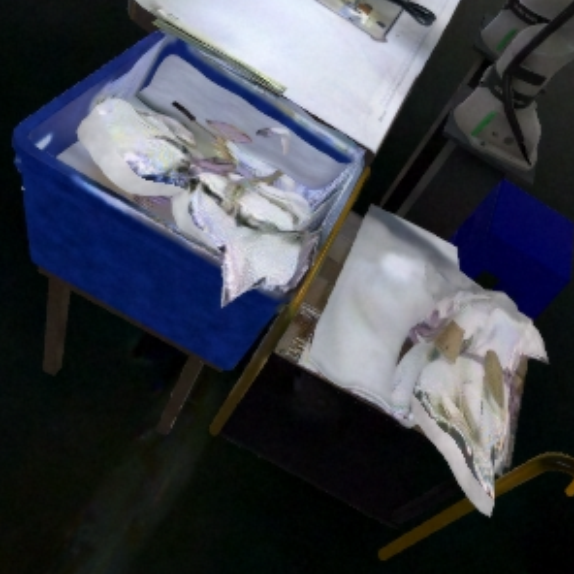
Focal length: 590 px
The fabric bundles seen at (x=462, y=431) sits 104.7 centimeters from the camera.
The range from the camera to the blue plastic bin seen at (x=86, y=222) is 95.0 centimeters.
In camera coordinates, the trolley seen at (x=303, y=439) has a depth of 147.4 centimeters.
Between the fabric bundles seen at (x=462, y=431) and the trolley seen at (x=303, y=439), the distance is 52.1 centimeters.
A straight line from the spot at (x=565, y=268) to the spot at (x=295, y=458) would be 95.2 centimeters long.
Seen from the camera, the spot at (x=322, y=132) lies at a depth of 114.2 centimeters.
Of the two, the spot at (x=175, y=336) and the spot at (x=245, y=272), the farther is the spot at (x=175, y=336).
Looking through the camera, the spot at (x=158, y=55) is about 115.3 centimeters away.
